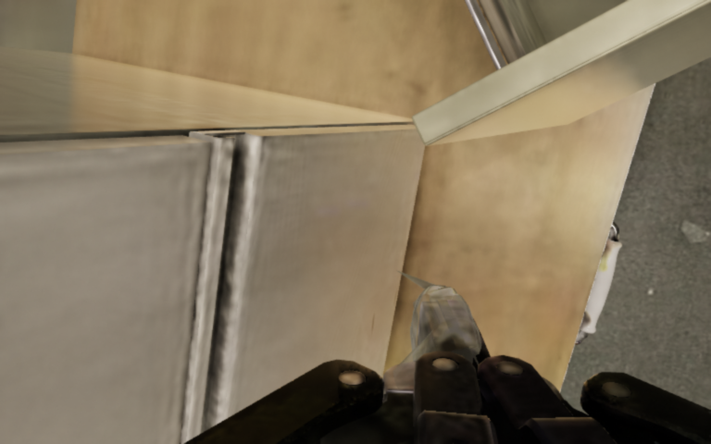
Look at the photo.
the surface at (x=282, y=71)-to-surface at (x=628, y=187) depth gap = 71 centimeters
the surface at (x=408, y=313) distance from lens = 65 centimeters
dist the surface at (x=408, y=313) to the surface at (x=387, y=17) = 29 centimeters
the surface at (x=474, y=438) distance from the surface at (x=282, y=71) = 61 centimeters
